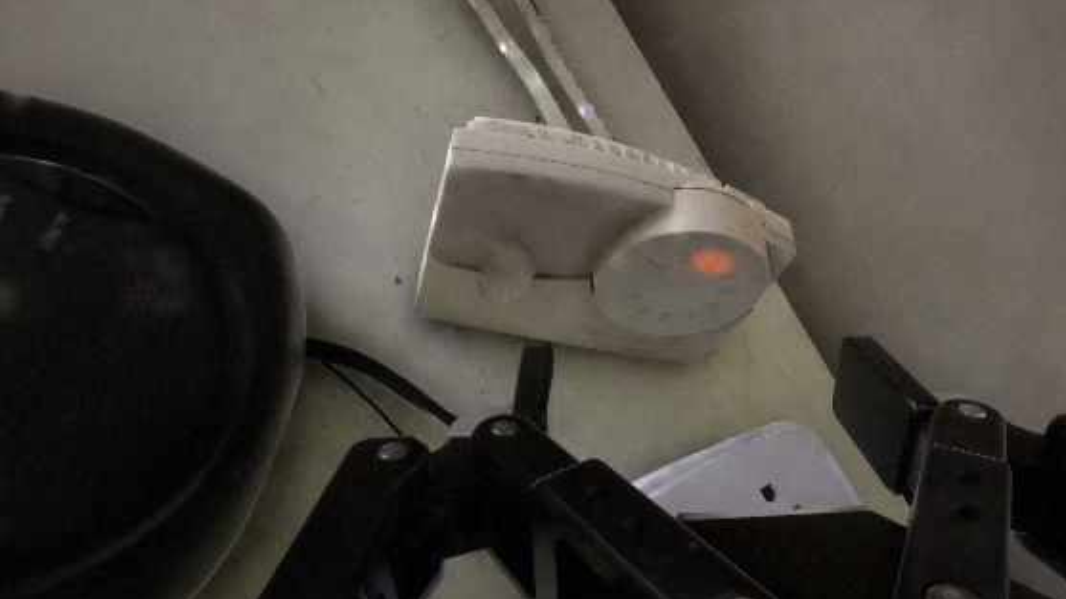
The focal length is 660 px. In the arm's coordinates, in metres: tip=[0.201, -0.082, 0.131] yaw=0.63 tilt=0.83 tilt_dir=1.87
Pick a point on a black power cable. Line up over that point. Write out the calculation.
Black power cable: pixel (341, 358)
Where the gripper would land: (598, 423)
Gap right in the picture: about -0.086 m
Gap up in the picture: about 0.009 m
Picture right, in the arm's axes = (cos(yaw), sin(yaw)) = (cos(0.63), sin(0.63)) = (0.808, 0.589)
Picture up, in the arm's axes = (-sin(yaw), cos(yaw)) = (-0.589, 0.808)
Move = gap right * picture right + gap up * picture up = -0.086 * (0.808, 0.589) + 0.009 * (-0.589, 0.808) = (-0.075, -0.043) m
Target = tip + move = (0.201, -0.082) + (-0.075, -0.043) = (0.126, -0.125) m
Length of the move = sqrt((-0.075)^2 + (-0.043)^2) = 0.086 m
Already lined up (within 0.02 m)? 0.086 >= 0.02, so no
